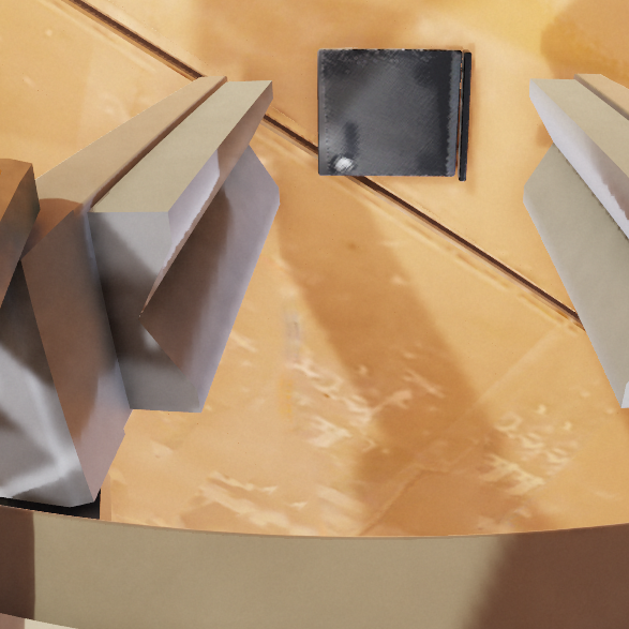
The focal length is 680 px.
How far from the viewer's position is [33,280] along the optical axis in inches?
1.88

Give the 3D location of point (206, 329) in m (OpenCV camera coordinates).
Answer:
(-0.011, 0.002, 0.071)

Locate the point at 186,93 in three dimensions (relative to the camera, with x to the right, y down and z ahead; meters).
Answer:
(-0.019, -0.031, 0.093)

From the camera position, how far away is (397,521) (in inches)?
6.78

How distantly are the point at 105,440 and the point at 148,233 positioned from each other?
20 millimetres

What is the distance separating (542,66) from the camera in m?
0.111

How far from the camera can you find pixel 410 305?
139 mm

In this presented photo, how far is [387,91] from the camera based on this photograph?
114mm

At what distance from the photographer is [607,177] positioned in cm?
6.4

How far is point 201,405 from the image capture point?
6.7 cm

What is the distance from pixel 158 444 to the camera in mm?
166

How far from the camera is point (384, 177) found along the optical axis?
125 mm

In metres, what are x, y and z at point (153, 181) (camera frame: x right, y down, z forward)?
(-0.015, -0.012, 0.063)

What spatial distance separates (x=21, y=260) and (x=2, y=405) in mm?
13
